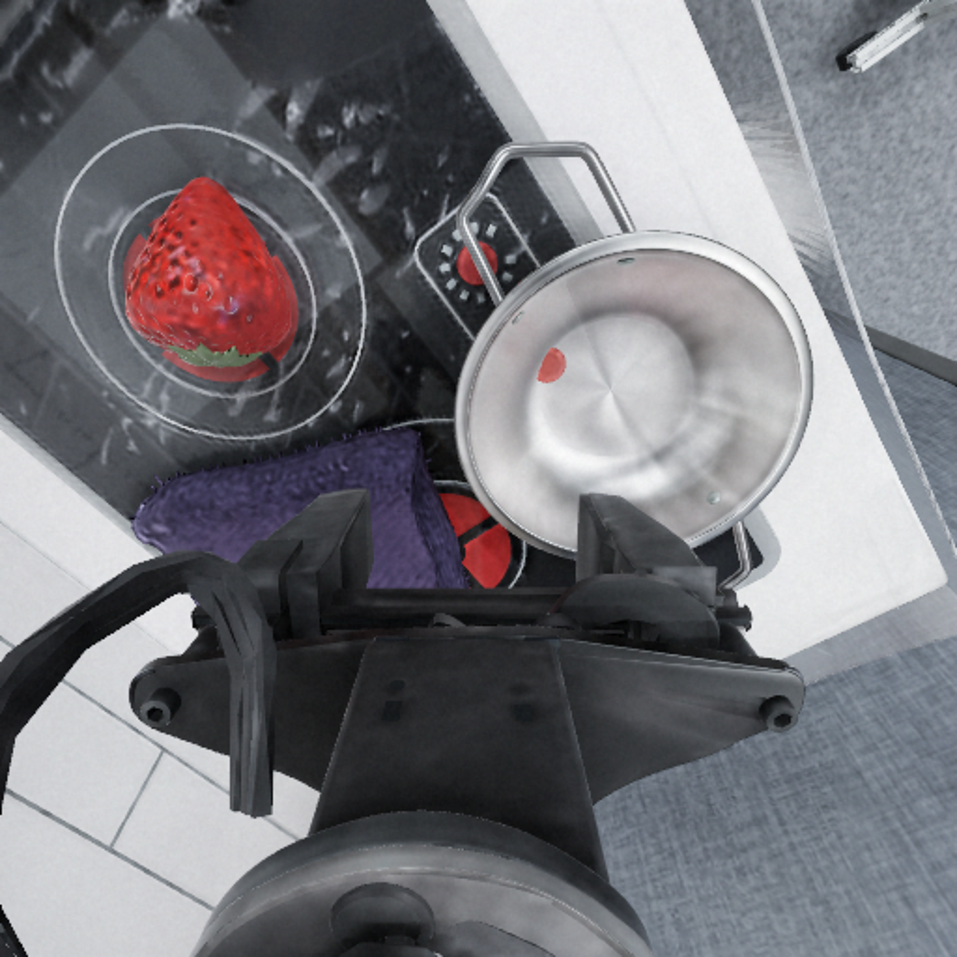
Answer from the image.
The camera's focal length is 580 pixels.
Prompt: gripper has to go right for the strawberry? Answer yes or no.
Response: no

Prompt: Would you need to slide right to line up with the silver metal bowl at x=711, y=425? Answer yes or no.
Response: yes

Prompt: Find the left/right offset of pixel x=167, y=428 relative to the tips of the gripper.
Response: 10.3 centimeters to the left

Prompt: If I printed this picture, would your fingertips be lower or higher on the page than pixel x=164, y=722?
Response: higher

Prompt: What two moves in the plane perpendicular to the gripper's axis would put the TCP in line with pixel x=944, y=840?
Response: 19.2 centimeters to the right, 15.3 centimeters down

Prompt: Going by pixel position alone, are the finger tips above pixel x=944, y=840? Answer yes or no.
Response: yes

